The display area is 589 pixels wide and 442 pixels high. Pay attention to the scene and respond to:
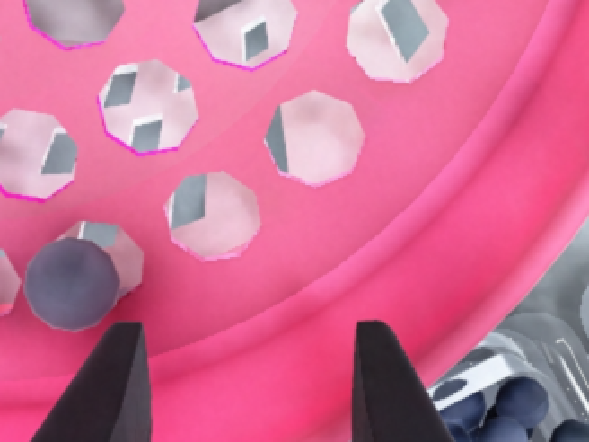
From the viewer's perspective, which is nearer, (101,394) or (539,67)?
(101,394)

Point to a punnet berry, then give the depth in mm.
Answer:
(509, 439), 315 mm

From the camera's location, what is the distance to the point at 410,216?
0.188m

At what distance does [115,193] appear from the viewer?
0.187 metres

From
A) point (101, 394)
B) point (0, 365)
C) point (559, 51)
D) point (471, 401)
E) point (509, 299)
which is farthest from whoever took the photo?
point (471, 401)

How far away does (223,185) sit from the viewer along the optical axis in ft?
0.730

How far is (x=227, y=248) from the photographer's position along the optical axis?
20.2 centimetres

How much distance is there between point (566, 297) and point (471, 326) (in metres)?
0.186

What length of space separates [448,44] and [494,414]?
0.573 feet

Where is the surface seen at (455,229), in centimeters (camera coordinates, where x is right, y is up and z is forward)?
(2.2, -0.1, 17.6)

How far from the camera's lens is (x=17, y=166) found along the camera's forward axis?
0.813 feet

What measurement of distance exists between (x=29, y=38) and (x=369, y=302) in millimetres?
59

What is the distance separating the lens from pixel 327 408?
16.5 cm

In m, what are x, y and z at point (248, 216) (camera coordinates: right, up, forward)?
(-0.007, 0.001, 0.208)

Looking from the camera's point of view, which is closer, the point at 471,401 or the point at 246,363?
the point at 246,363

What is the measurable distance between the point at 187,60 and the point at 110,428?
0.267ft

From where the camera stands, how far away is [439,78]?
0.180m

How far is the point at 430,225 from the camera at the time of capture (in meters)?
0.186
